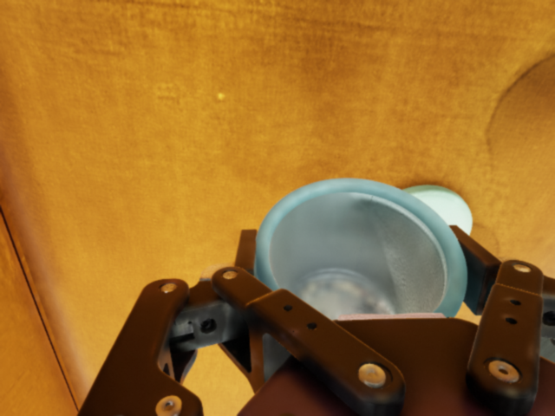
Q: If I'm looking through this camera, how far away is the point at (252, 263)?
A: 12.7 cm
Q: Which one is closer up, the point at (540, 280) or the point at (279, 219)?
A: the point at (540, 280)
Q: The point at (543, 190): more than 19 cm from the lens or not? Answer yes or no.
A: yes
Q: the depth at the point at (405, 55)?
A: 20.1 cm
Q: What's the range from the camera to the point at (322, 59)?
A: 19.9 cm
